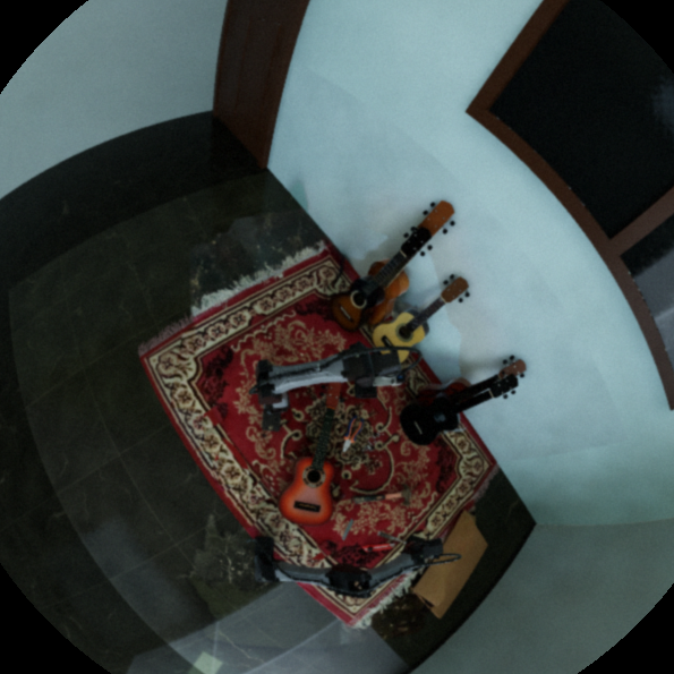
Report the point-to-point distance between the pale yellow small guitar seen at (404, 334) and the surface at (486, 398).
Roughly 46 cm
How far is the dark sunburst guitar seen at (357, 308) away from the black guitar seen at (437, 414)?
Roughly 56 cm
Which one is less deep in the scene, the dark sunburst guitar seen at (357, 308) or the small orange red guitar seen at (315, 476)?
The small orange red guitar
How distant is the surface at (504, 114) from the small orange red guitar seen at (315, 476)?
Roughly 138 cm
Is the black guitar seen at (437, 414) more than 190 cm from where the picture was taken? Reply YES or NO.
NO
